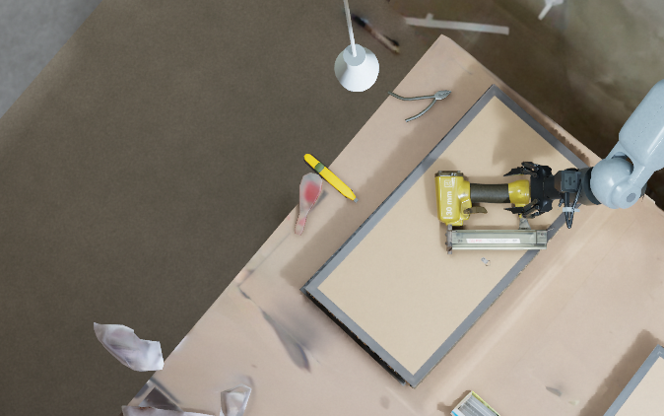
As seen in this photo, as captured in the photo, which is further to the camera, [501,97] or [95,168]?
[95,168]

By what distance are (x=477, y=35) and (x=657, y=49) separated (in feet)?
1.50

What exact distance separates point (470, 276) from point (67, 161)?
1.49 metres

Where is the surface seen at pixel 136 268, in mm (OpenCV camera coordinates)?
(-494, 153, 5540)

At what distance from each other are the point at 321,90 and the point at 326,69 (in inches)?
2.18

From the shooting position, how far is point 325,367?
4.55 m

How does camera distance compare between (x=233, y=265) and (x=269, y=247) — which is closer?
(x=269, y=247)

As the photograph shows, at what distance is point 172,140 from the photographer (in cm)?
558.7

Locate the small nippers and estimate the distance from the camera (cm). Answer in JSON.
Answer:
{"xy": [439, 94], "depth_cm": 462.1}

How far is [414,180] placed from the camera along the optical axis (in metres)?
4.52

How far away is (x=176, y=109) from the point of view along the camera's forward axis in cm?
559.9

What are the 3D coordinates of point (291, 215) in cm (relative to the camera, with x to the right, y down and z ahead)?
(-8.6, 1.6, 460.5)

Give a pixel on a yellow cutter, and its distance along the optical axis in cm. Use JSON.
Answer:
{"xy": [330, 178], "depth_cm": 460.1}

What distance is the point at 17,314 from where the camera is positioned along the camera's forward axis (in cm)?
553.6

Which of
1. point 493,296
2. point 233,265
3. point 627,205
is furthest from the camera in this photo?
point 233,265

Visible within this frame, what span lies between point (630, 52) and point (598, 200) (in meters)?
1.43

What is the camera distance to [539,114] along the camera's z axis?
461.4cm

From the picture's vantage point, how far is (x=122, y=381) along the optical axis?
549.7cm

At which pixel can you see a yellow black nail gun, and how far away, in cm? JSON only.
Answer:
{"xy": [458, 192], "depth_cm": 445.3}

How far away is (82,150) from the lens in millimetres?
5594
